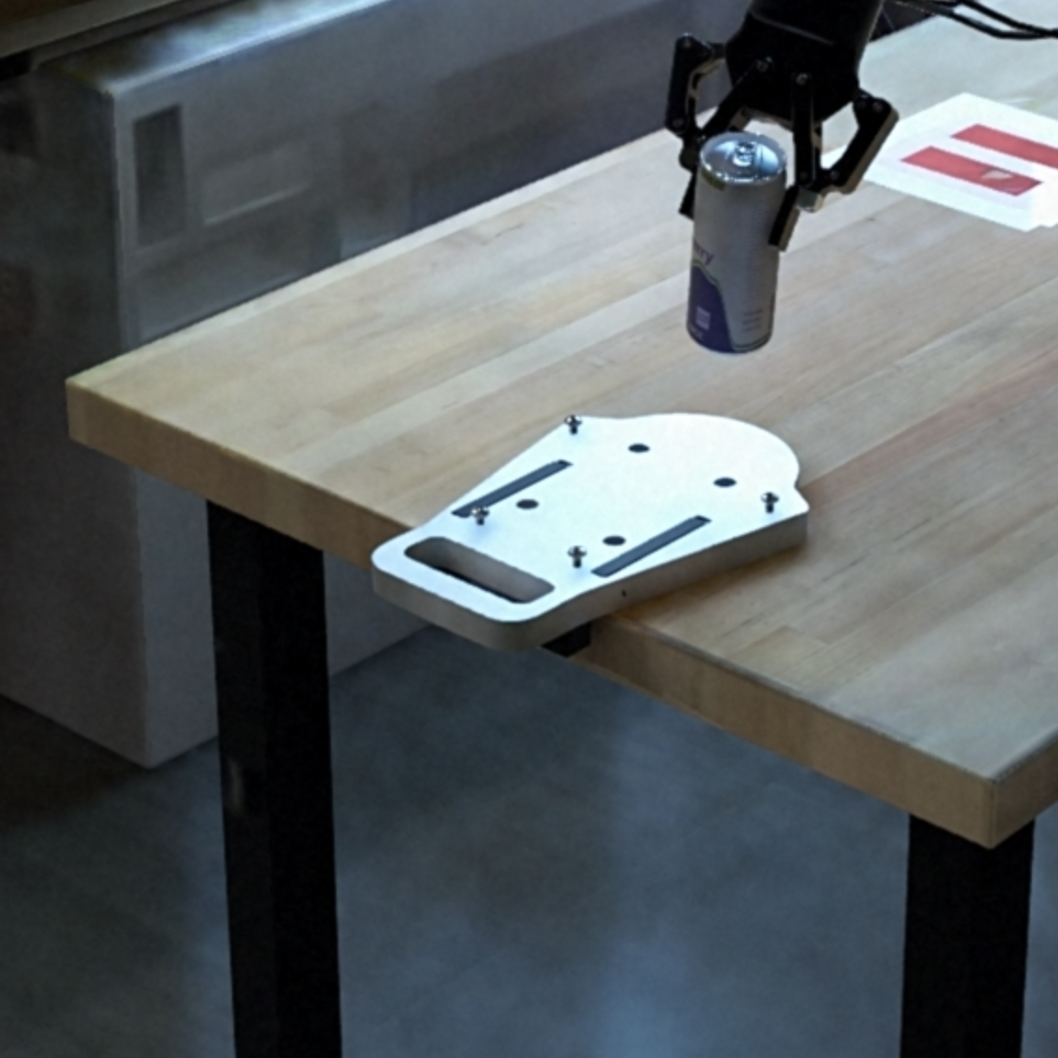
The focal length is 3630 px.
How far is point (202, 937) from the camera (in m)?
3.055
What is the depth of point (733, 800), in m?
3.282
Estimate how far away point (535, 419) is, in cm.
231.5
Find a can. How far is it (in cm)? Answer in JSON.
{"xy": [756, 184], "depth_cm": 211.1}
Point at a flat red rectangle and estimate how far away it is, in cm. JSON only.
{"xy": [1040, 178], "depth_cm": 271.6}
